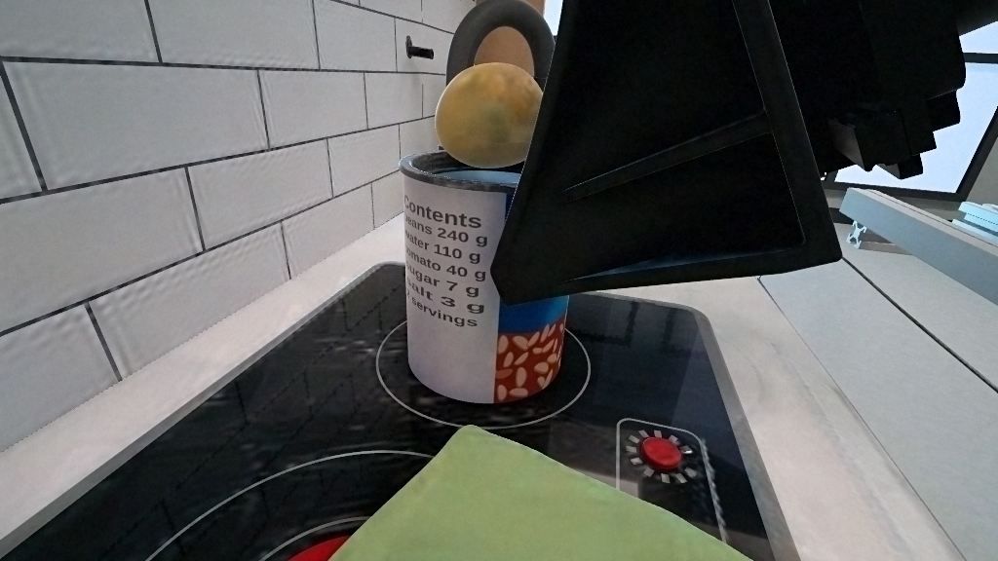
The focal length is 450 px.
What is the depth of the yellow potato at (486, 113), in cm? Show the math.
Real size ≈ 3.3 cm
Edge pixels: (473, 166), (499, 63)
Size in the image = √((499 - 473)² + (166 - 63)²) = 106 px
Depth = focal length · real size / size in the image = 450 · 3.3 / 106 = 14.0 cm
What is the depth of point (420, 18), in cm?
36.8
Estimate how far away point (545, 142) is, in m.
0.100
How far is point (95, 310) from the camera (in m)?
0.157
